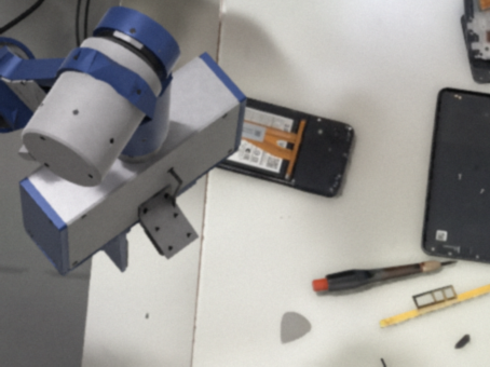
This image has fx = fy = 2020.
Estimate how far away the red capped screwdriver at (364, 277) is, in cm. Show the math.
Real span ≈ 13.3 cm
Opposite edges: (312, 286), (457, 262)
Span in pixels = √((457 - 312)² + (286 - 262)²) = 147 px
Distance = focal length · real span / span in pixels = 2020 · 13.3 / 147 = 182.8 cm
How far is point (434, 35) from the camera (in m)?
1.877
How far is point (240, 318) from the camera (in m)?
1.751
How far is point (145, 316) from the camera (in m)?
1.760
